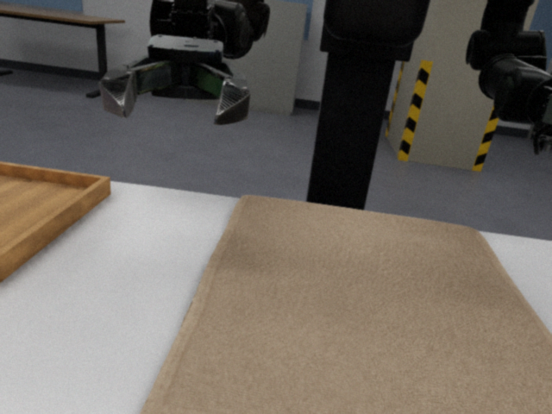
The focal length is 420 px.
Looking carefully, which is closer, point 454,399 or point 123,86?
point 454,399

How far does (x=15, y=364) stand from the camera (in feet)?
0.989

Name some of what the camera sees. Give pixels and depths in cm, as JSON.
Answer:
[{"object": "wooden tray wall", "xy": [64, 214], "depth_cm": 47.0}]

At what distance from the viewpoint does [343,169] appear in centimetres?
103.0

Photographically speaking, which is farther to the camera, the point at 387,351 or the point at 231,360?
the point at 387,351

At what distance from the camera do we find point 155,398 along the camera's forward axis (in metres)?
0.280

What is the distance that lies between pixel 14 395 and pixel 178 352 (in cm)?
10.9

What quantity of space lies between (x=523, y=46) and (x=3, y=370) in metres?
0.928

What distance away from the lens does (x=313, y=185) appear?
3.464ft

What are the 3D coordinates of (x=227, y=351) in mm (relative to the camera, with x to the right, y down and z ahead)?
(-37, 111, 322)

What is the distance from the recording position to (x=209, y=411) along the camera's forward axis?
0.275 meters

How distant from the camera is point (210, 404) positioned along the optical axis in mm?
280

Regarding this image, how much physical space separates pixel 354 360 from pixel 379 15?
61.5cm

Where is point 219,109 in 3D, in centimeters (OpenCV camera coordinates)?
(-5.0, -8.7, 37.3)

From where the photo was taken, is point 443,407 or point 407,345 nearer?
point 443,407

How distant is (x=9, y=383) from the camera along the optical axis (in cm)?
28.7

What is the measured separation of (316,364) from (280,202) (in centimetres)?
29.2

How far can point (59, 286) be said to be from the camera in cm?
38.6
